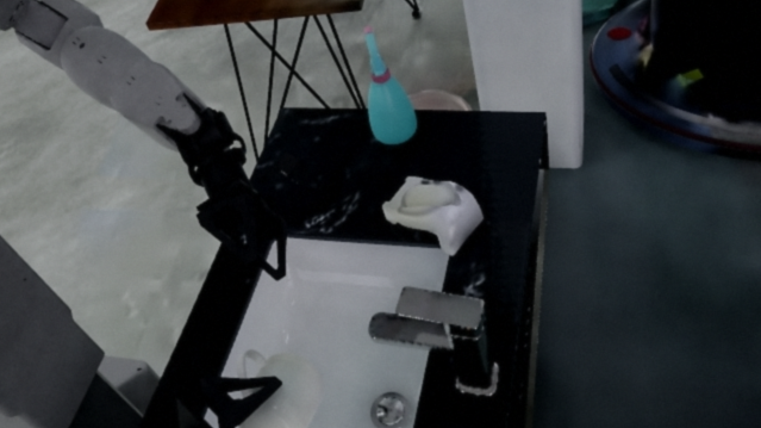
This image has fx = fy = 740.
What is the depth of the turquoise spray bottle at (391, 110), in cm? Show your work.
Physical span ~ 7.6 cm
Edge pixels: (369, 116), (411, 105)
Apparent span = sqrt((411 - 369)**2 + (116 - 105)**2) = 43 px
Depth = focal length * physical span / apparent span = 740 * 7.6 / 43 = 130.8 cm
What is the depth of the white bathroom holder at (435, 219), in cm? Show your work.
Physical span ~ 13.4 cm
Edge pixels: (399, 189), (472, 230)
Apparent span = sqrt((472 - 399)**2 + (230 - 189)**2) = 84 px
Depth = focal length * physical span / apparent span = 740 * 13.4 / 84 = 118.0 cm
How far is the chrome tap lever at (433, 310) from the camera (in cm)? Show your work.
Physical span ~ 10.5 cm
Edge pixels: (396, 304), (484, 319)
Apparent span = sqrt((484 - 396)**2 + (319 - 304)**2) = 89 px
Depth = focal length * physical span / apparent span = 740 * 10.5 / 89 = 87.3 cm
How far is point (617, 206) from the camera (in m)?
1.764
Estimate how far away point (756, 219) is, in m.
1.662
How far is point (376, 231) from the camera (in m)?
1.178
